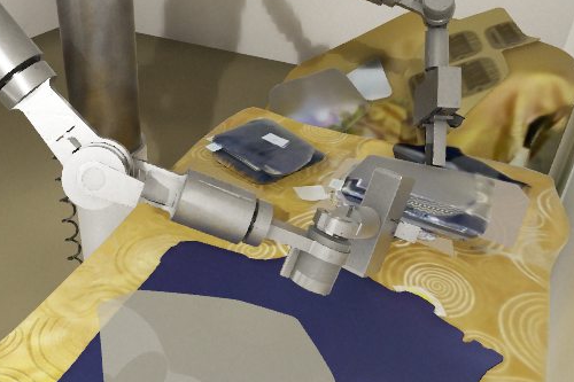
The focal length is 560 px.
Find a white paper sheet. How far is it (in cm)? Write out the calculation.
Pixel: (370, 77)
Edge pixels: (355, 87), (385, 75)
Size in pixels = sqrt((385 - 355)**2 + (87 - 75)**2) = 32 px
True size ~ 13.7 cm
Distance from the camera = focal length * true size / size in pixels = 560 * 13.7 / 32 = 239.8 cm
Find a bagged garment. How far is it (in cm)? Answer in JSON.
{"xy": [258, 151], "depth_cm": 120.1}
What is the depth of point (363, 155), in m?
1.284
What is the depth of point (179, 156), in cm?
281.3
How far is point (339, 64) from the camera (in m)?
2.706
